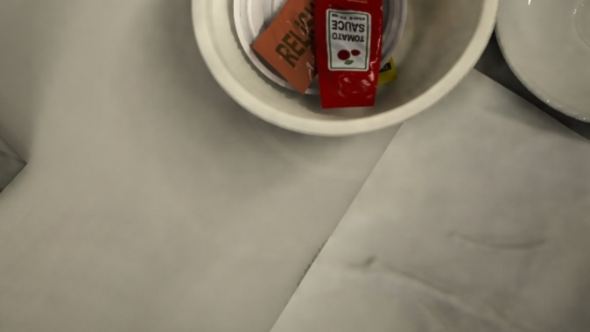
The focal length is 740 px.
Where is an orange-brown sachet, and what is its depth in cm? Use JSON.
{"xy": [282, 47], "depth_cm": 39.5}
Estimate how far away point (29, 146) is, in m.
0.442
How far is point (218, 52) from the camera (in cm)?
37.8
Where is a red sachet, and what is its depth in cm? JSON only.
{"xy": [352, 53], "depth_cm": 38.1}
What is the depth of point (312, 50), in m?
0.395
